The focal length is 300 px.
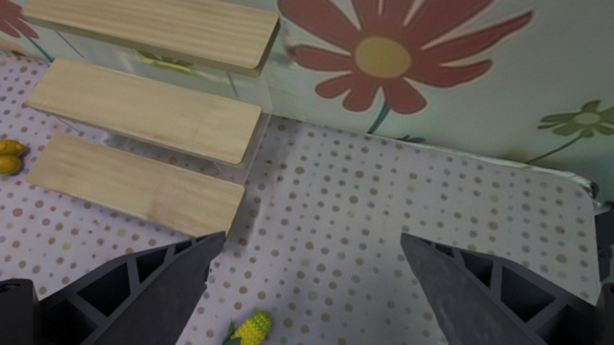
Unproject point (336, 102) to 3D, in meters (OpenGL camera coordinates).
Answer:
(0.029, 0.070, -0.295)

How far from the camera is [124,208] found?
0.26 meters

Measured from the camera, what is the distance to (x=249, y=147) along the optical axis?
24.1cm

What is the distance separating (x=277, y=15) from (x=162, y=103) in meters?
0.12

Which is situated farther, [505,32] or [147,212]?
[147,212]

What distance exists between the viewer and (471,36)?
190 mm

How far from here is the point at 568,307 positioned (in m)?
0.06

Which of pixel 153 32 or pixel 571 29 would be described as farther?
pixel 153 32

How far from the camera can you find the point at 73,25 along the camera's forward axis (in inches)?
8.91

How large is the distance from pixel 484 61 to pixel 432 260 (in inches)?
7.55

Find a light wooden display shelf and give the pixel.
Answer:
[124,85]

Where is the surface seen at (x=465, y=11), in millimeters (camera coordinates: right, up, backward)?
(93, 94, -173)

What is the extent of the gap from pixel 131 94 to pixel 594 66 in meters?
0.35

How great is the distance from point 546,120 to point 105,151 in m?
0.41

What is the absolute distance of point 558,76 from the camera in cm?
21.9

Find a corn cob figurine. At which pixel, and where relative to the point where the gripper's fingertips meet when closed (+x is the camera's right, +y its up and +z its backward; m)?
[252, 337], offset (-0.050, -0.117, -0.139)

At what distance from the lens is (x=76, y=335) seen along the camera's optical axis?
0.07 metres

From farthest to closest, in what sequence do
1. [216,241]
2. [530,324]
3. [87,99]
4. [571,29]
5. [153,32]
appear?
[87,99] → [153,32] → [571,29] → [216,241] → [530,324]

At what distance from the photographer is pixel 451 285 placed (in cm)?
7.9
